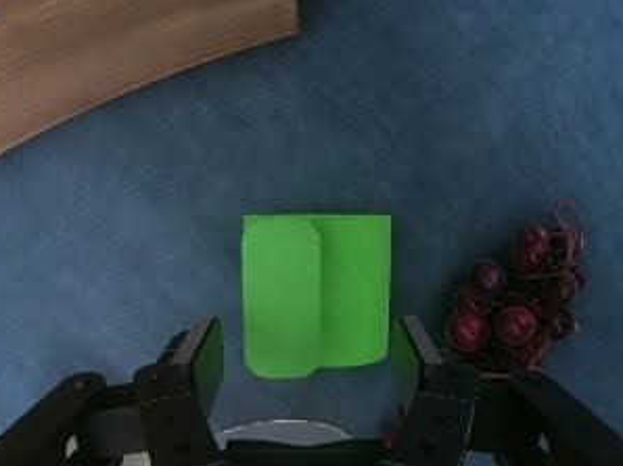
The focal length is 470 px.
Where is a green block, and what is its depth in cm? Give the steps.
Position in the image: (343, 281)
Opposite edges: (316, 215), (316, 367)
Size in pixels = 367 − 215 = 152 px
Real size ≈ 5.8 cm
Depth = focal length × real size / size in pixels = 470 × 5.8 / 152 = 17.9 cm
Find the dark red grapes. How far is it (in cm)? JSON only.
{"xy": [548, 312], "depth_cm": 20.7}
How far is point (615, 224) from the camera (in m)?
0.225
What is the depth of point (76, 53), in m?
0.145
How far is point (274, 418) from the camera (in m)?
0.234
